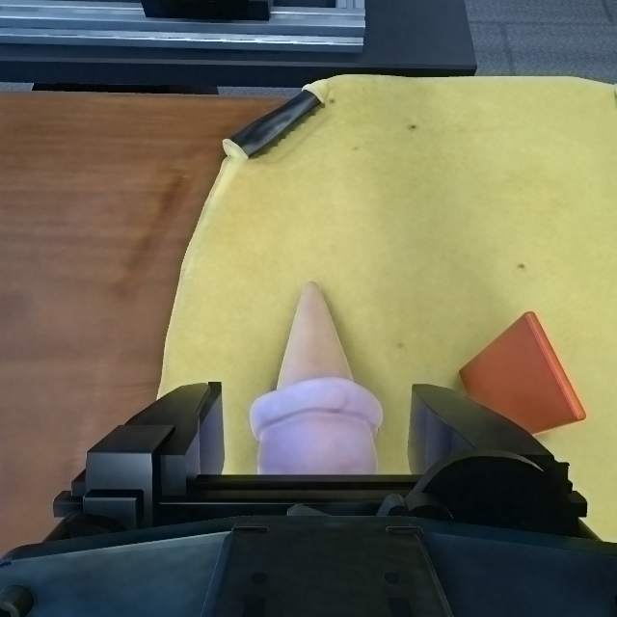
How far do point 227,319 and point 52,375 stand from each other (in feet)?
0.227

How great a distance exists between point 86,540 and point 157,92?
1.894ft

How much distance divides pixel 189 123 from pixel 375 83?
98mm

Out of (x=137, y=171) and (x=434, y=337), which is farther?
(x=137, y=171)

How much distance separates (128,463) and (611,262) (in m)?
0.200

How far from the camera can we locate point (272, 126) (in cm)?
20.8

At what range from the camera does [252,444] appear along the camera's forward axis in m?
0.157

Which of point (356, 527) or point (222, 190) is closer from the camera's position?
point (356, 527)

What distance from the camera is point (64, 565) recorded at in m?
0.063

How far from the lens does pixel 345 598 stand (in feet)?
0.164

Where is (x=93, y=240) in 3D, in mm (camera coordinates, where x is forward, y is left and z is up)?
(193, 94, 30)

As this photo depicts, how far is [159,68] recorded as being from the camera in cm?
32.5

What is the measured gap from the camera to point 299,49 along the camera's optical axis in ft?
1.052

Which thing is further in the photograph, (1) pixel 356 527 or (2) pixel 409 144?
(2) pixel 409 144

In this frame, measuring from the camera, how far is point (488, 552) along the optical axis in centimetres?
6.3

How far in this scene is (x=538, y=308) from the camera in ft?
0.586

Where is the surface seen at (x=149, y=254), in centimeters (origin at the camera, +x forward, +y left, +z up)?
(19.0, 6.9, 2.3)
